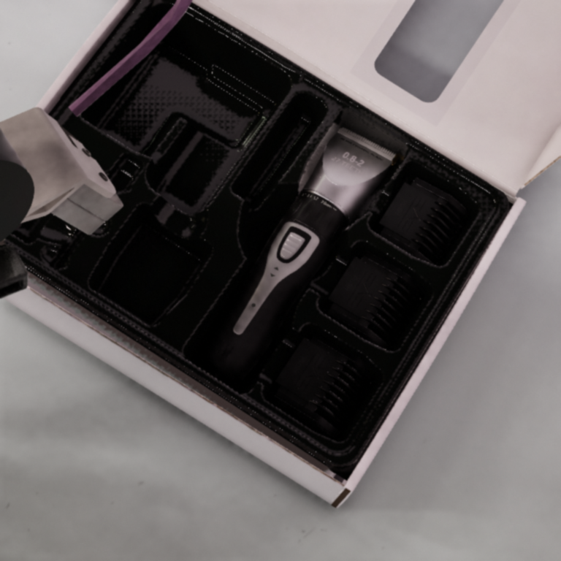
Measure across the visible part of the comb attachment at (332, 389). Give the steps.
Real span: about 4.9 cm
Opposite edges: (287, 361), (359, 406)
Apparent span = sqrt((359 - 287)^2 + (406 - 361)^2) = 85 px
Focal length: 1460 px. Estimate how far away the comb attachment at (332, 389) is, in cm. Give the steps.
Depth = focal length * real span / apparent span = 1460 * 4.9 / 85 = 84.2 cm
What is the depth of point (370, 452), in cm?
81.4
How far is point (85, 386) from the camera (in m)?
0.873
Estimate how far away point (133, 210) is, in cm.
85.3
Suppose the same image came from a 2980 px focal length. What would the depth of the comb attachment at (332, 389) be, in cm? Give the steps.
Depth = focal length * real span / apparent span = 2980 * 4.9 / 85 = 171.8 cm
